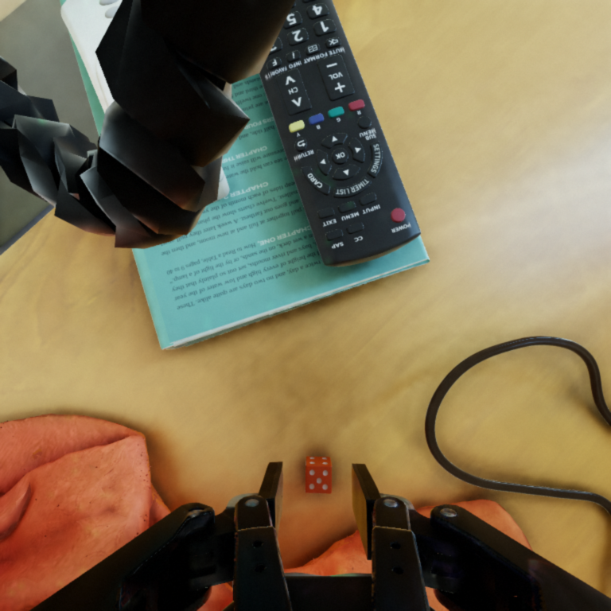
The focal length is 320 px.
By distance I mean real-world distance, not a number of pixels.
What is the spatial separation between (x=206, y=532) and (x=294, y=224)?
0.480ft

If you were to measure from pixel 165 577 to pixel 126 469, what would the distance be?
87 millimetres

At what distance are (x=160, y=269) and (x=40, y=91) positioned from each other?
34.3cm

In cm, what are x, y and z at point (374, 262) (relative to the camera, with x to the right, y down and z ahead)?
(3.9, -2.4, 17.8)

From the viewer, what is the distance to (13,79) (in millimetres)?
33

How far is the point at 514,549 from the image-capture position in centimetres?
8.9

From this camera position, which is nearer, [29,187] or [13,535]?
[29,187]

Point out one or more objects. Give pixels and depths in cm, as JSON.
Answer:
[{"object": "black remote control", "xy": [373, 209], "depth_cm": 15.5}, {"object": "black power cord", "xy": [456, 375], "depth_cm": 16.2}]

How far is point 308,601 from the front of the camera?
74mm

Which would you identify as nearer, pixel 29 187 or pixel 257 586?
pixel 29 187

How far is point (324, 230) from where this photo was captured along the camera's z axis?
0.513 ft

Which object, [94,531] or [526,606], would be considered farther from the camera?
[94,531]

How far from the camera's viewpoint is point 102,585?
0.076 m

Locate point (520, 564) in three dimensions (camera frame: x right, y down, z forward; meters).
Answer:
(0.057, 0.068, 0.083)

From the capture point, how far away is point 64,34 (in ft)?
1.068

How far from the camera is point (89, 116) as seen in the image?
403 millimetres

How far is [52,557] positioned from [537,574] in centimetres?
19.5

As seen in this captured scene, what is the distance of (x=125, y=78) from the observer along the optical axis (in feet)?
0.052
